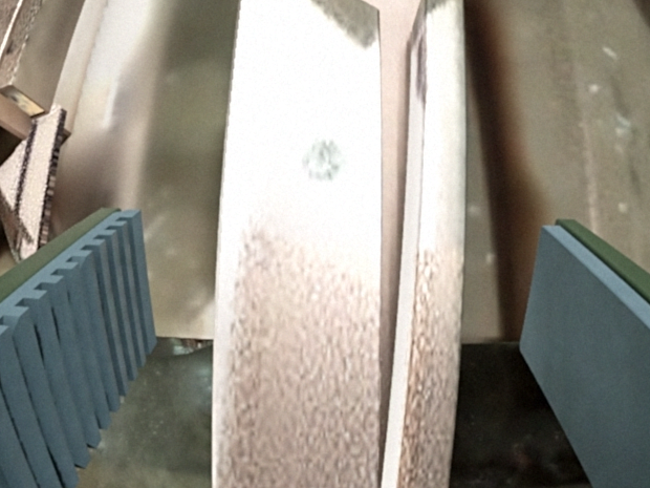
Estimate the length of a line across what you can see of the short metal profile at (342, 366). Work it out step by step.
True size ≈ 4.4 cm
Opposite edges: (212, 361), (458, 372)
Size in pixels = √((458 − 212)² + (372 − 361)²) = 246 px
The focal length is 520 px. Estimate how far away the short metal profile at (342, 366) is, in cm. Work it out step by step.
Depth = focal length × true size ÷ size in pixels = 520 × 4.4 ÷ 246 = 9.3 cm
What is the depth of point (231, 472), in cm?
8.1
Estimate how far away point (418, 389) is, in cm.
9.0
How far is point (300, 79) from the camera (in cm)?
9.6
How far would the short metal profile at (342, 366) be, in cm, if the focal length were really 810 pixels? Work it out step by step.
Depth = focal length × true size ÷ size in pixels = 810 × 4.4 ÷ 246 = 14.5 cm
